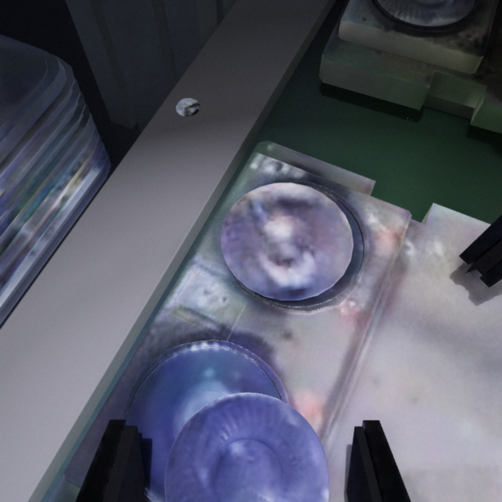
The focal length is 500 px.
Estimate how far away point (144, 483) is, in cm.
13.5
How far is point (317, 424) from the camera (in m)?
0.145
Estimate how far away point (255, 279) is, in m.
0.162
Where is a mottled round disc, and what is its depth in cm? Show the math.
Position in the image: (270, 242)
Endpoints: (220, 241), (352, 241)
Apparent size = 352 - 220 = 132 px
Actual size ≈ 4.5 cm
Depth = focal length × actual size / apparent size = 500 × 4.5 / 132 = 17.0 cm
